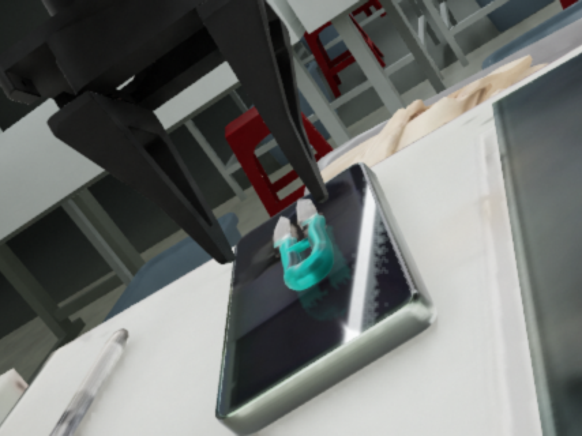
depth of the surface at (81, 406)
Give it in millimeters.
358 millimetres
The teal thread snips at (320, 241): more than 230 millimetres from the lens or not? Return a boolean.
true
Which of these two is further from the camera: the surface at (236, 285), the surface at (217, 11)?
the surface at (236, 285)
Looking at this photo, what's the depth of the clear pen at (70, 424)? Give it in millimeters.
347 millimetres
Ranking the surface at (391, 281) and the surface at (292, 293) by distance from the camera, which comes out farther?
the surface at (292, 293)
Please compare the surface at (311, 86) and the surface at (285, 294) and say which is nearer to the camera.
the surface at (285, 294)
